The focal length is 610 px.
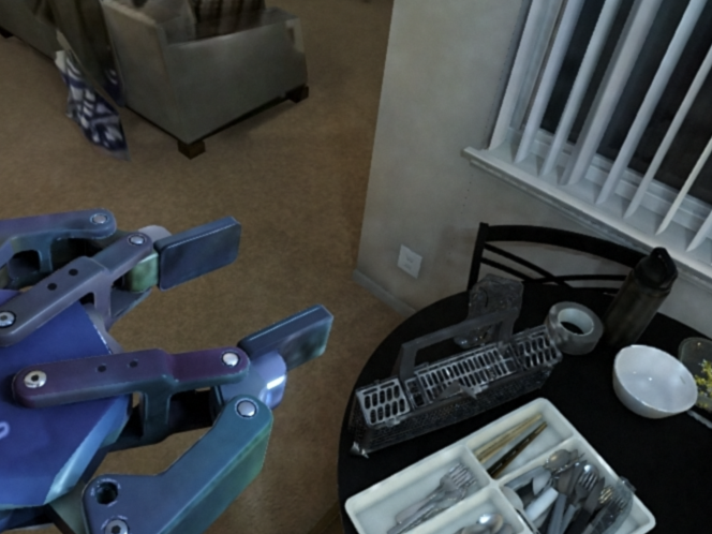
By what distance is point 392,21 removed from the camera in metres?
1.758

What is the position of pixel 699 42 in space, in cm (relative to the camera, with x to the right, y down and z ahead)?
(76.2, -50.8, 143.5)

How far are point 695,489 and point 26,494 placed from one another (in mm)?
1451

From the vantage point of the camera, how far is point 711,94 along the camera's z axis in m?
1.483

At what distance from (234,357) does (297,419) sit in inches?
79.06

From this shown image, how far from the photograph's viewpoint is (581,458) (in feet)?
4.401

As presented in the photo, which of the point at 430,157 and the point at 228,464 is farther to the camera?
the point at 430,157

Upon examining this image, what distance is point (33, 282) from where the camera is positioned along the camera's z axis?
0.225m

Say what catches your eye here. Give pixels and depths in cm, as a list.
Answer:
- grey dishwasher cutlery basket [494,395]: 135.4 cm
- white cutlery tray [559,433]: 137.5 cm
- chair [557,237]: 166.7 cm
- water bottle [629,299]: 144.9 cm
- white bowl [634,385]: 148.6 cm

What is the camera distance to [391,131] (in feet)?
6.556

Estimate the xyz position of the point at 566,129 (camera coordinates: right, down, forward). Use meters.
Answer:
(0.543, -0.365, 1.653)

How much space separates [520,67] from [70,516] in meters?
1.661

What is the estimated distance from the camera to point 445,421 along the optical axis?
1343 mm

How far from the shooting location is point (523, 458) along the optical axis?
1336 millimetres

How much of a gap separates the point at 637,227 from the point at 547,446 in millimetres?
636

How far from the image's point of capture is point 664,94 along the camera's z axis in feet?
5.072

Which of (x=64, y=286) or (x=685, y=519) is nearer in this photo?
(x=64, y=286)
